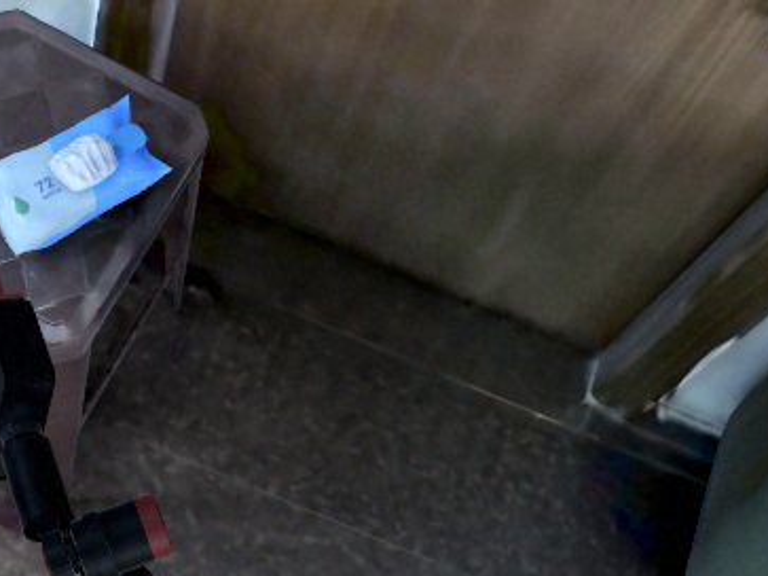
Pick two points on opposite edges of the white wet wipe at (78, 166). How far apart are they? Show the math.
Real size: about 6.9 cm
Edge pixels: (60, 179), (112, 144)
Size in pixels = sqrt((112 - 60)^2 + (179 - 144)^2) = 63 px
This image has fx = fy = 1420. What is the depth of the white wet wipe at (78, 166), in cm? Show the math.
Distance = focal length * real size / size in pixels = 1420 * 6.9 / 63 = 155.5 cm
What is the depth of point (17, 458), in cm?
117.6
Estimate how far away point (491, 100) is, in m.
1.806
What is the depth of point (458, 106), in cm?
184.0
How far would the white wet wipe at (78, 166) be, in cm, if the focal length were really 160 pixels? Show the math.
Distance = focal length * real size / size in pixels = 160 * 6.9 / 63 = 17.5 cm
